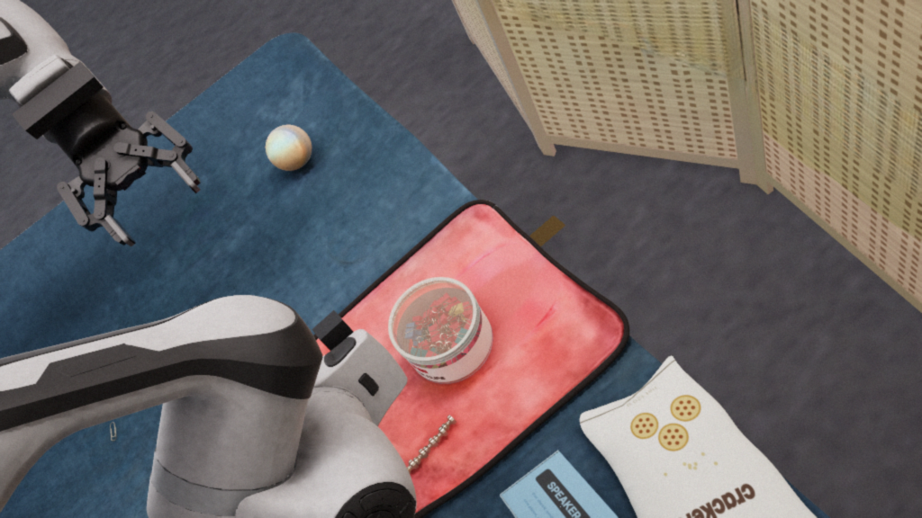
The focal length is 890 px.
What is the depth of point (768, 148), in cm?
174.6
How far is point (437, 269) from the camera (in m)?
1.11
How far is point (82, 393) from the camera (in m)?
0.49
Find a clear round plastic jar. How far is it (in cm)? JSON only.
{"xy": [463, 364], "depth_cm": 99.0}
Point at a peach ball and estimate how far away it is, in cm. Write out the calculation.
Position in the image: (288, 154)
Edge pixels: (265, 147), (311, 147)
Span in the image = 311 − 265 = 46 px
Real span ≈ 6.3 cm
Distance from the camera = focal length × real span ÷ span in the image = 890 × 6.3 ÷ 46 = 121.9 cm
